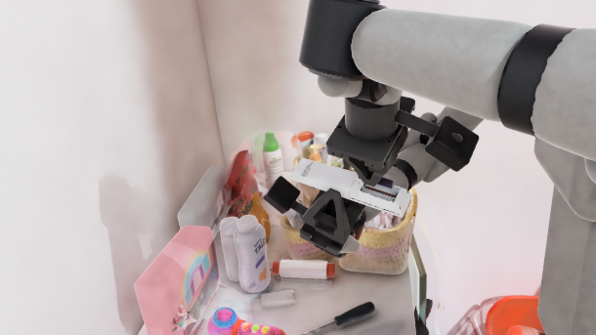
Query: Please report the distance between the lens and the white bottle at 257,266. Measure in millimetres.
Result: The camera is separated from the white bottle at 257,266 by 1010 millimetres.
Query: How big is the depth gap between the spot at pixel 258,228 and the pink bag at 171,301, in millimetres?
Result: The depth offset of the spot at pixel 258,228 relative to the pink bag at 171,301 is 131 millimetres.
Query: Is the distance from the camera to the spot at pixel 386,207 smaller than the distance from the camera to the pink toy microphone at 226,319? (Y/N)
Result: Y
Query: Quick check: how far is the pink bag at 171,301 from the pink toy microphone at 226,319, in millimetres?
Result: A string stretched from the pink bag at 171,301 to the pink toy microphone at 226,319 would measure 101 millimetres.
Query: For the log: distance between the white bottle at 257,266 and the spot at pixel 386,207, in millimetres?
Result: Measured point to point, the white bottle at 257,266 and the spot at pixel 386,207 are 444 millimetres apart.
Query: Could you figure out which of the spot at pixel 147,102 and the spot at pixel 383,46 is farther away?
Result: Comparing the spot at pixel 147,102 with the spot at pixel 383,46, the object at greater depth is the spot at pixel 147,102.
